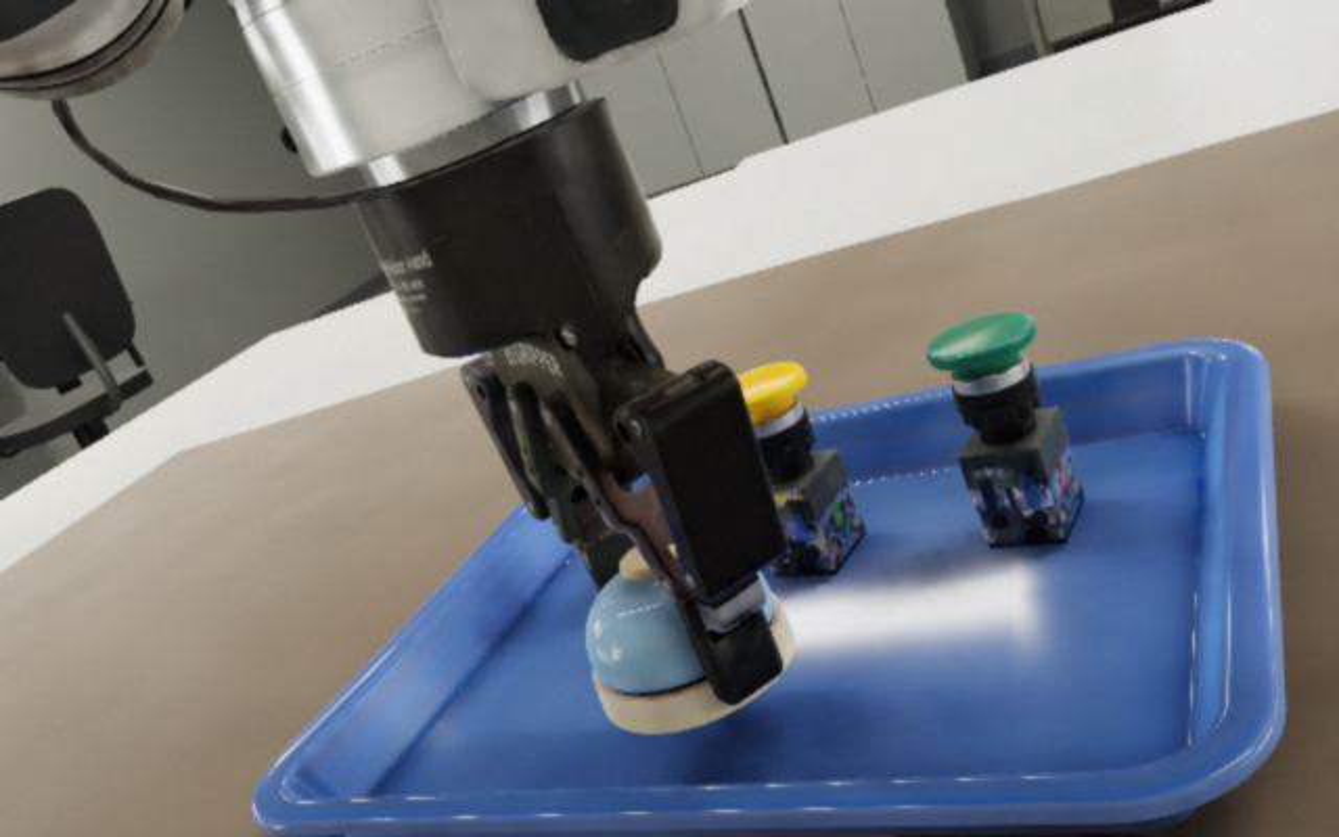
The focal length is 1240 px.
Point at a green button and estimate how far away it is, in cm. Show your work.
Location: (996, 404)
Opposite edges: (974, 318), (1042, 545)
Apparent size = sqrt((1042 - 974)^2 + (545 - 318)^2) = 237 px
Real size: about 8.3 cm
Distance from the camera = focal length * real size / apparent size = 1240 * 8.3 / 237 = 43.4 cm
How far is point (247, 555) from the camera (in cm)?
79.6
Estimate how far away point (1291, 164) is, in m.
0.72
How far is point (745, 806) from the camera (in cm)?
32.1
